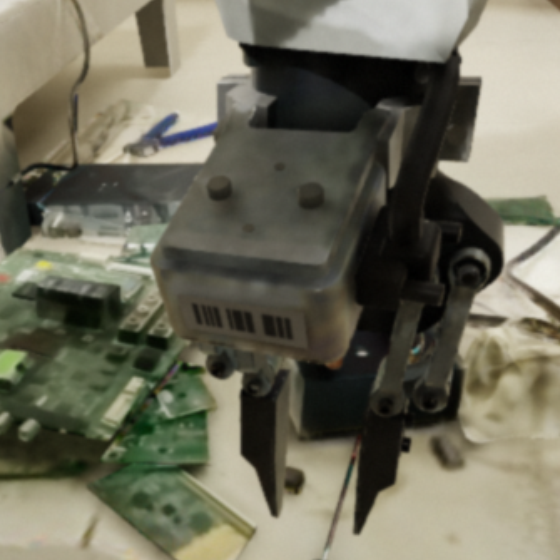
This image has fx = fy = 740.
From the lens, the surface at <228, 178> is about 16.2 centimetres away.
Between the surface at <295, 488> and the green circuit board seen at <24, 321>, the lens is nearest to the surface at <295, 488>.
Checking the surface at <450, 50> against the surface at <450, 358>, the farther from the camera turns out to be the surface at <450, 358>.
Relative to the camera, the surface at <356, 139> sits at a depth of 17.0 centimetres.
The segment joining the surface at <228, 178> and the green circuit board seen at <24, 321> has a length of 30.5 centimetres.
Out of the surface at <293, 338> and the surface at <176, 497>, closest to the camera is the surface at <293, 338>.
